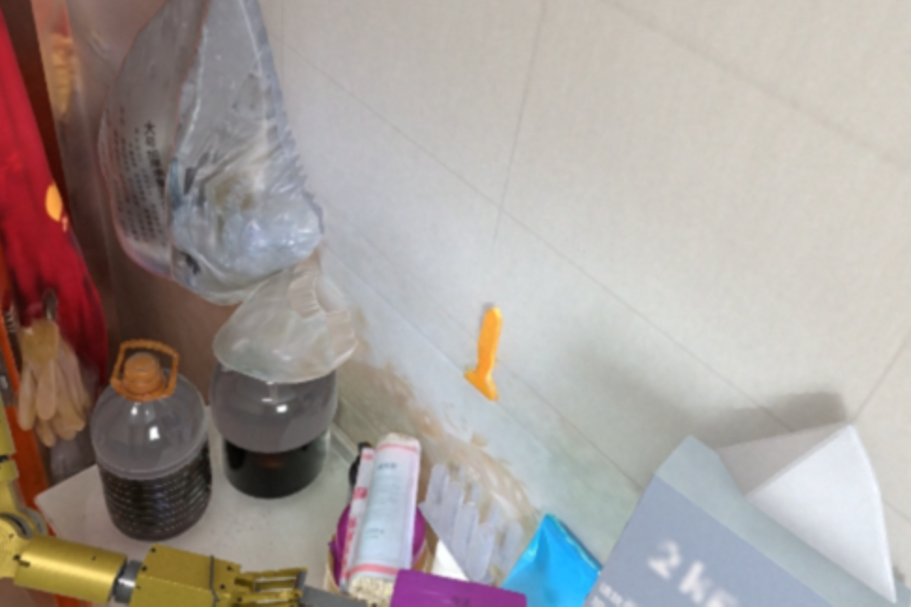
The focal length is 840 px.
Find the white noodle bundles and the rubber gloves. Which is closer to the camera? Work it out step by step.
White noodle bundles: at (368, 566), depth ≈ 112.2 cm
Rubber gloves: at (66, 413), depth ≈ 136.0 cm
Compare the depths: 112.2 < 136.0
Answer: white noodle bundles
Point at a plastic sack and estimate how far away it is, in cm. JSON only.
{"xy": [225, 236], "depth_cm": 124.3}
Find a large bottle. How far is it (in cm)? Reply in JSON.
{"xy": [167, 473], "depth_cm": 124.3}
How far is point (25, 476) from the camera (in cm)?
142.7
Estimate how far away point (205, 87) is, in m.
1.22
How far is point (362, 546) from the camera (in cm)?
114.9
